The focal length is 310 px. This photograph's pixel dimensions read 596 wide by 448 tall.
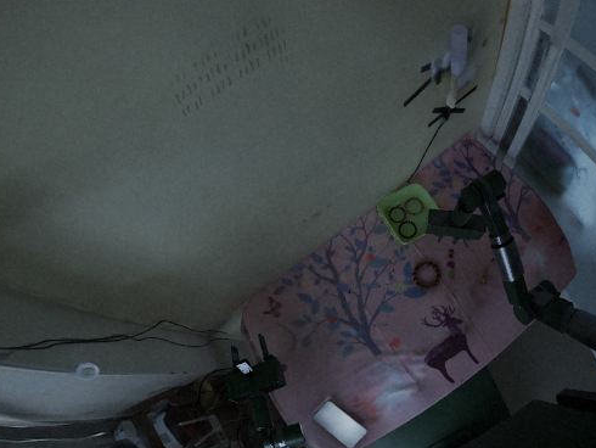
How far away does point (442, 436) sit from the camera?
2.923ft

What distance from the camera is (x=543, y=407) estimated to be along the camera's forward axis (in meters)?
0.314

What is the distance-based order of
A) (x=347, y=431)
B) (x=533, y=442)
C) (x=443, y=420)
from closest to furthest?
(x=533, y=442), (x=347, y=431), (x=443, y=420)

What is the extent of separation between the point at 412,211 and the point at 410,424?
0.784 meters

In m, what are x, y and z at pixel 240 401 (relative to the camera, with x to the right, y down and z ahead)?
(-0.153, 0.469, 0.733)

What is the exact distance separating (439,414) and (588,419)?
35.11 inches

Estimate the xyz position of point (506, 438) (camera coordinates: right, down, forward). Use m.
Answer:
(0.298, 0.306, 0.304)

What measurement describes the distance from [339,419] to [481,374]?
578mm

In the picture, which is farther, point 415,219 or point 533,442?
point 415,219

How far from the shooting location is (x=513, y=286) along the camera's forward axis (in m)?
0.583

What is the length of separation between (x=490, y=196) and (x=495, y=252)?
12.8 cm

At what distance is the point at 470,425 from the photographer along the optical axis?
0.875 metres

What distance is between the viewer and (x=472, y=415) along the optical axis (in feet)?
2.912

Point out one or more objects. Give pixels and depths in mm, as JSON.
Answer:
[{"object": "green plastic basket", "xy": [410, 230], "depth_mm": 974}]

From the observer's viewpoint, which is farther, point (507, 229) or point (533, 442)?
point (507, 229)

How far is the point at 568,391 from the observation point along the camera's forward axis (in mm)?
299

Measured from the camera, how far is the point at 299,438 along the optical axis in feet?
1.975

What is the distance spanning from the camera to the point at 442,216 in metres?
0.727
